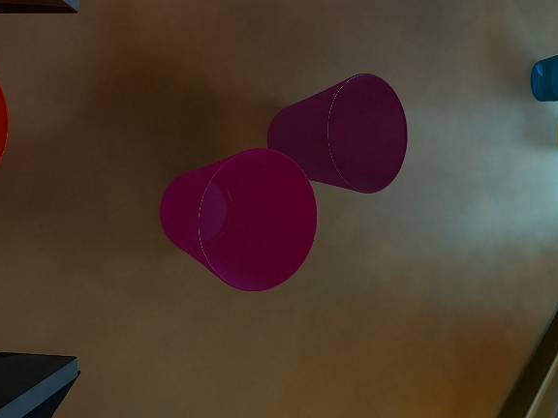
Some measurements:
The pink plastic cup seen at [261, 205] has a depth from the camera of 0.293 m.
The segment joining the pink plastic cup seen at [261, 205] and the purple plastic cup seen at [355, 130] has a length of 0.103 m.
Between the purple plastic cup seen at [355, 130] and the surface at [10, 12], the object deeper in the scene is the purple plastic cup seen at [355, 130].
In the depth comparison of the surface at [2, 410] and the surface at [17, 356], the closer one is the surface at [2, 410].
From where the picture was taken, the surface at [5, 393] is about 0.113 m away.
Going straight from the surface at [20, 0] to the surface at [63, 8] covers 0.011 m.
